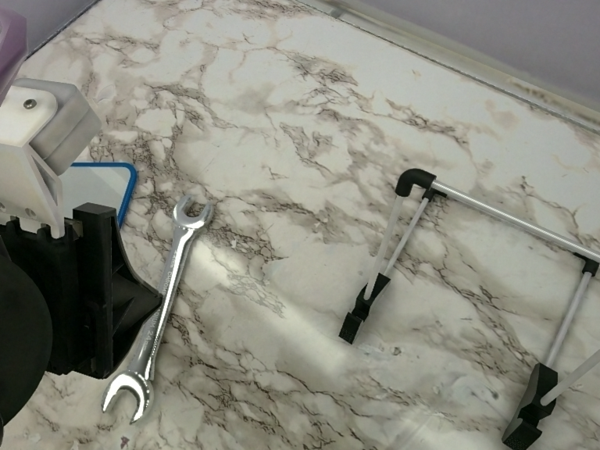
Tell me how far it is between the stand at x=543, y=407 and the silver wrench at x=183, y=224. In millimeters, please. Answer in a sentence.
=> Measured point to point, the stand at x=543, y=407 and the silver wrench at x=183, y=224 are 345mm apart.
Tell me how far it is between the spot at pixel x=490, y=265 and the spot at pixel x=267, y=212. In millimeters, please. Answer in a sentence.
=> Measured point to point, the spot at pixel x=490, y=265 and the spot at pixel x=267, y=212 are 217mm apart.
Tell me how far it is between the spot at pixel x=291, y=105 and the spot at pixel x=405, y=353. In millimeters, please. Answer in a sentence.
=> Measured point to point, the spot at pixel x=291, y=105 and the spot at pixel x=405, y=353 are 299mm apart.
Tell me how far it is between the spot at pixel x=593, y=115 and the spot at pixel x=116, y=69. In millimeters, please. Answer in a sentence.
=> Measured point to point, the spot at pixel x=593, y=115 and the spot at pixel x=116, y=69 are 578mm apart.
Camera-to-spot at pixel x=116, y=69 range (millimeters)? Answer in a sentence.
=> Relative to the camera, the spot at pixel x=116, y=69 sits at a depth of 557mm.
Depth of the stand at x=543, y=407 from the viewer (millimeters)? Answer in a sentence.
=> The camera is separated from the stand at x=543, y=407 by 284mm.
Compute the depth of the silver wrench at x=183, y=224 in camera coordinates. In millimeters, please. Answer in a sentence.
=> The depth at the silver wrench at x=183, y=224 is 422mm.
